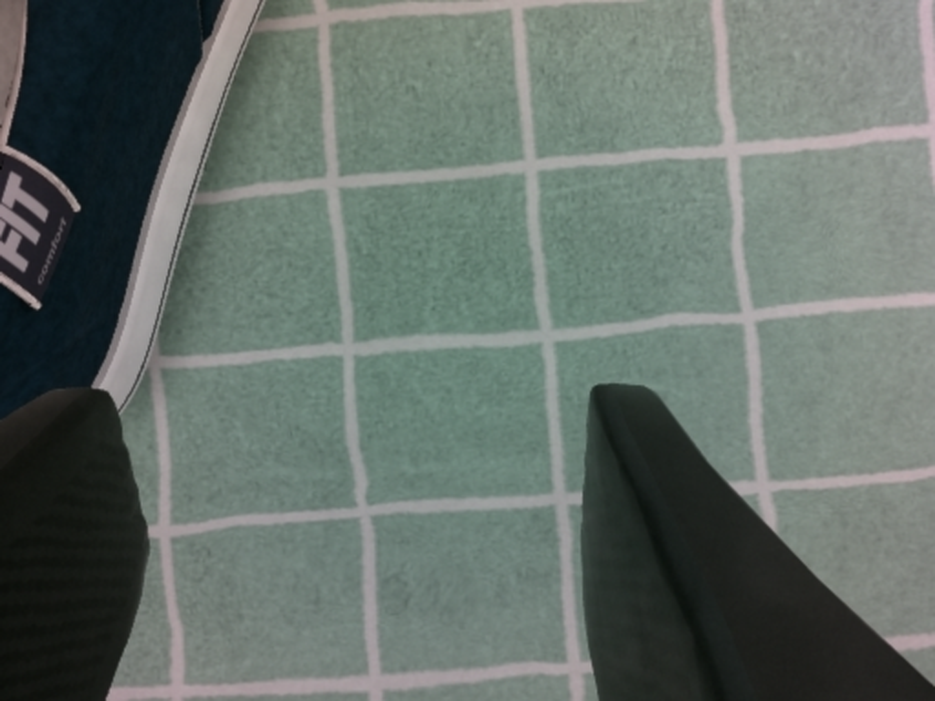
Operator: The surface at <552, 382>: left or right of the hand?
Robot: right
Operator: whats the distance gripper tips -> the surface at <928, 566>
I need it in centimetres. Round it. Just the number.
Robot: 18
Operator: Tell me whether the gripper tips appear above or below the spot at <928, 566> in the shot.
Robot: above
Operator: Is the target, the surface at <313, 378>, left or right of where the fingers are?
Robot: left
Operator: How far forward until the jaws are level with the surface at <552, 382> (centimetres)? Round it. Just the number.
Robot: 11
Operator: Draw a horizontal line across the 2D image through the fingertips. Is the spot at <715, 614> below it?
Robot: yes
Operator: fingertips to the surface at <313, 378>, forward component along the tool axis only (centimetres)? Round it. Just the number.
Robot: 11
